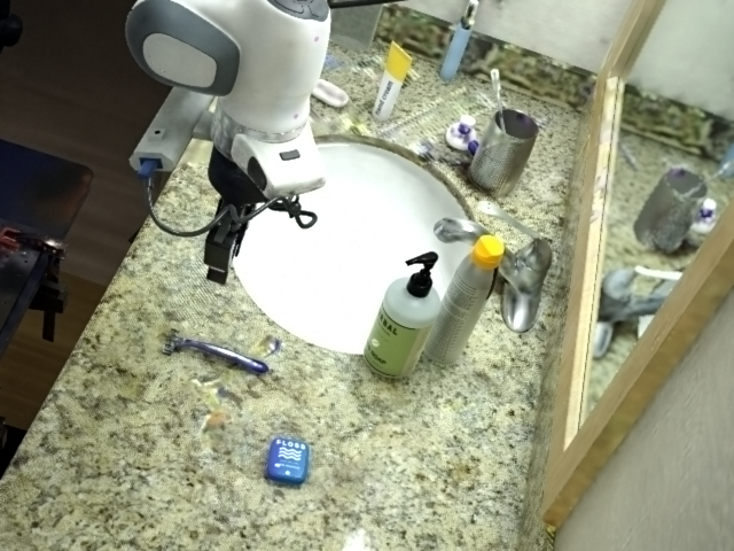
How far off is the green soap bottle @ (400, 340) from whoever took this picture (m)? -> ~1.32 m
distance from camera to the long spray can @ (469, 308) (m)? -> ~1.34 m
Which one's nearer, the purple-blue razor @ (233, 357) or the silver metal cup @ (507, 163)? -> The purple-blue razor
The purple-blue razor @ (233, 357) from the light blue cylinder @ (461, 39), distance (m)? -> ~0.72 m
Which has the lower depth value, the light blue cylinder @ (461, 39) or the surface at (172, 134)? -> The surface at (172, 134)
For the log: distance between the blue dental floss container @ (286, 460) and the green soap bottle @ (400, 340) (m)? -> ~0.20 m
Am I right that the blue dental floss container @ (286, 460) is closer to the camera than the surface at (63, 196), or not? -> Yes
